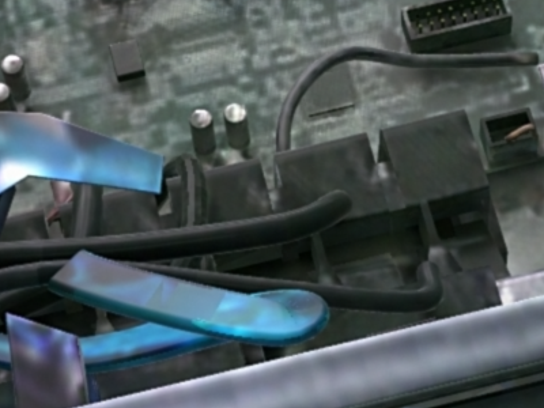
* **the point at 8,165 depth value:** 37.9 cm
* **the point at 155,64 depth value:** 54.8 cm
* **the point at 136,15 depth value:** 55.4 cm
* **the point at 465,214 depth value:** 47.0 cm
